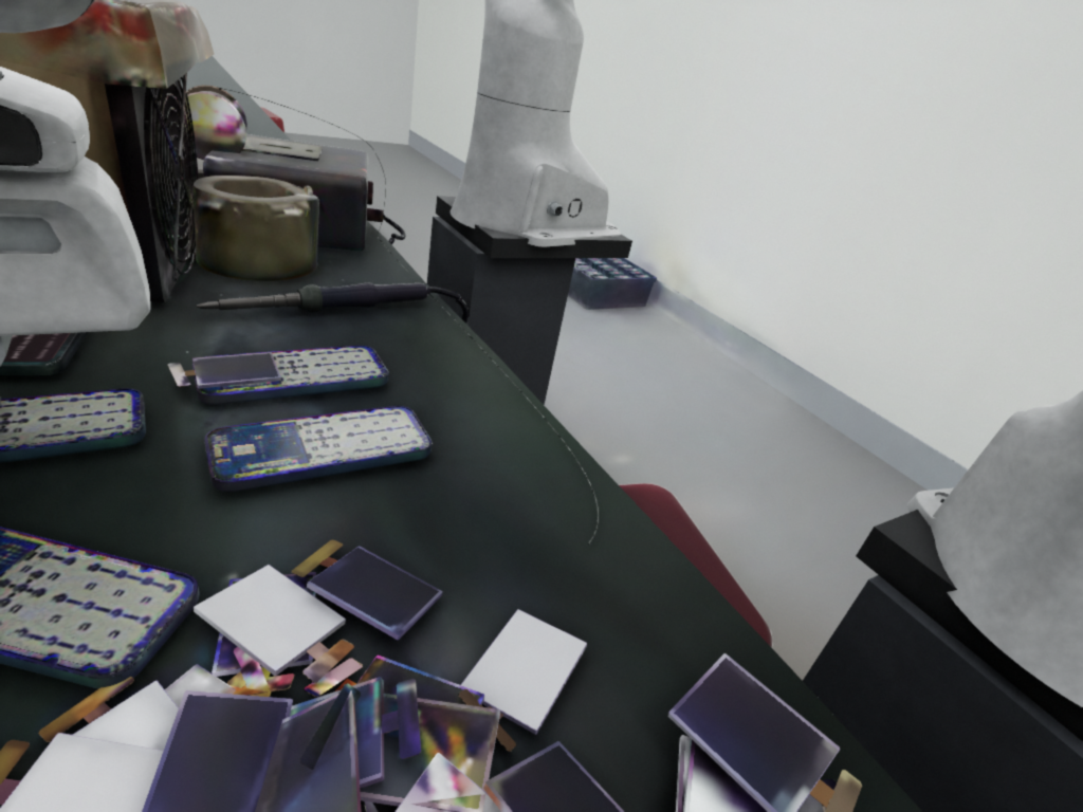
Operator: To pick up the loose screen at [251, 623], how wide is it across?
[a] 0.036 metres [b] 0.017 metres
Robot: [a]
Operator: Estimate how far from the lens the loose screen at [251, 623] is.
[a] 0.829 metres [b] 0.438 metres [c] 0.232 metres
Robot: [c]
